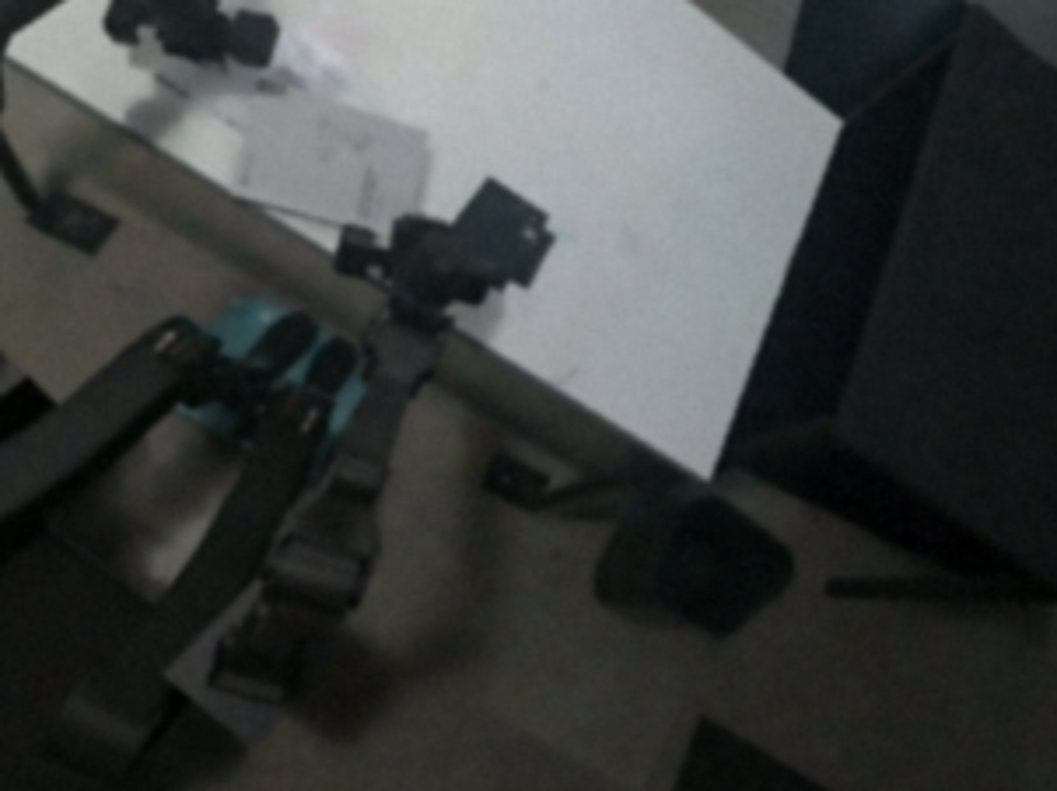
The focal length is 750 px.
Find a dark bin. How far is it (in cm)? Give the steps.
Pixel: (656, 551)
Edges: (626, 522), (751, 619)
Size in pixels = sqrt((751 - 626)^2 + (619 - 522)^2) = 158 px
True size ≈ 35.3 cm
Distance from the camera = focal length * true size / size in pixels = 750 * 35.3 / 158 = 167.6 cm
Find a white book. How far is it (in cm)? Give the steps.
Pixel: (288, 134)
Edges: (314, 220), (346, 105)
Size in pixels = sqrt((346 - 314)^2 + (220 - 105)^2) = 119 px
True size ≈ 15.5 cm
Distance from the camera = focal length * true size / size in pixels = 750 * 15.5 / 119 = 97.7 cm
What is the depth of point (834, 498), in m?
2.114
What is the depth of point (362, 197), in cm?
97.1
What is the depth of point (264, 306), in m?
1.592
